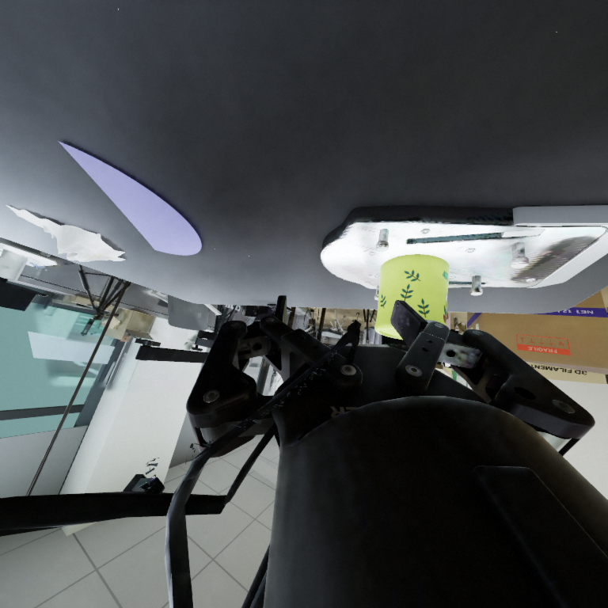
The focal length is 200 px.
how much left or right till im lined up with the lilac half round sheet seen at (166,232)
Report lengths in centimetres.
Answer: 28.1 cm left
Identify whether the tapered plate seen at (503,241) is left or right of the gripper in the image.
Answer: right
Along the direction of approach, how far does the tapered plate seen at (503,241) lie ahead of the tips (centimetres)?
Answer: approximately 4.9 cm
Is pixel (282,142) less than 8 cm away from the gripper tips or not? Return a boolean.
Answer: false
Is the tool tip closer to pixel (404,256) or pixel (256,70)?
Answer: pixel (404,256)
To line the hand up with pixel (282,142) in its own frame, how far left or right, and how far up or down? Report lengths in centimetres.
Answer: 4.9 cm left and 12.5 cm up
